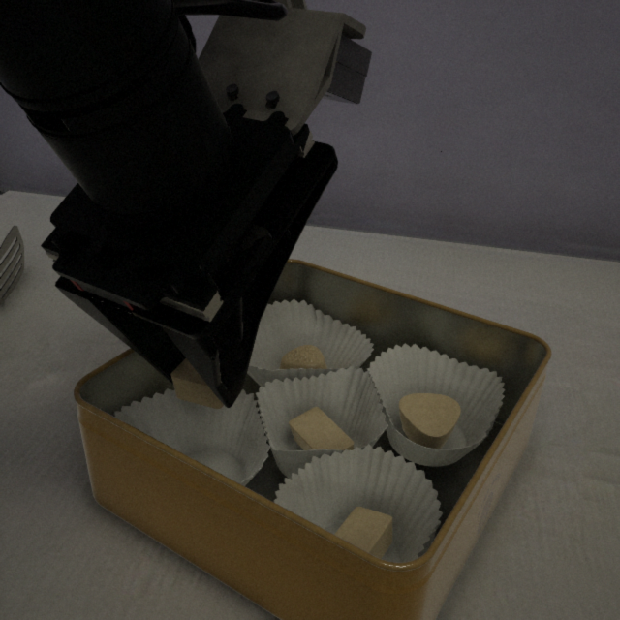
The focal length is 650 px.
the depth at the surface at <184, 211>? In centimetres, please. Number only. 22.6
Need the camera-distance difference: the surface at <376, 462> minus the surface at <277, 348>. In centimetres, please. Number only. -11.0
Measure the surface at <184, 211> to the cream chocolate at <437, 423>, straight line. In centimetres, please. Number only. 18.4
